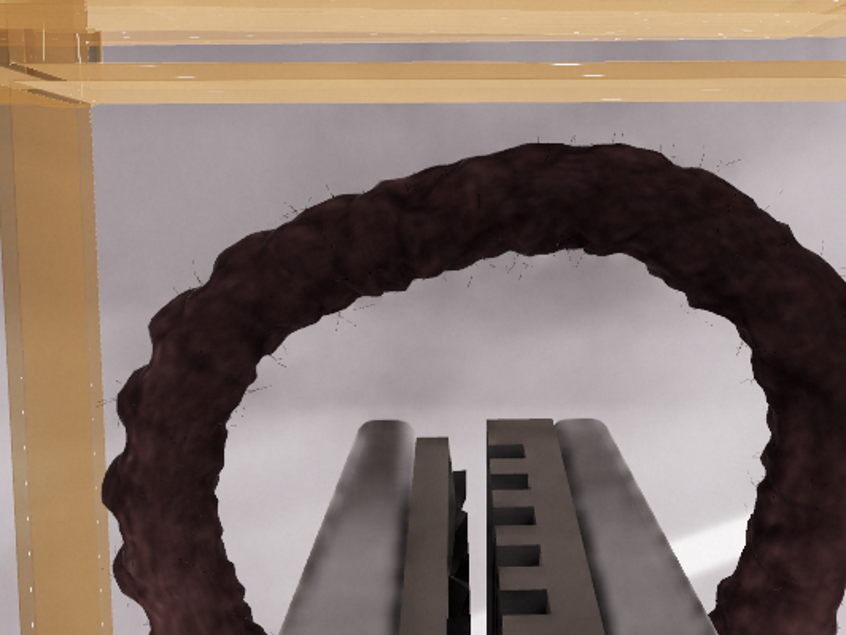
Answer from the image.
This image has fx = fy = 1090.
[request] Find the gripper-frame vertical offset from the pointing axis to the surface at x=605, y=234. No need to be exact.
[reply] 0.02 m up
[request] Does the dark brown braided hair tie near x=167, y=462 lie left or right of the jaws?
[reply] Left
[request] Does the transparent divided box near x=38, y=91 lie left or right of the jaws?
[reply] Left
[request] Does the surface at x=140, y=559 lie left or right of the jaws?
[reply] Left
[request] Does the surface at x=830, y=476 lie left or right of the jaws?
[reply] Right
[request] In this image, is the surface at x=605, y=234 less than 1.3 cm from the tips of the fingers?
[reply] No
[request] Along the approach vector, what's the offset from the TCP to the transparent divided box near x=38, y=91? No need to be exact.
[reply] 0.02 m
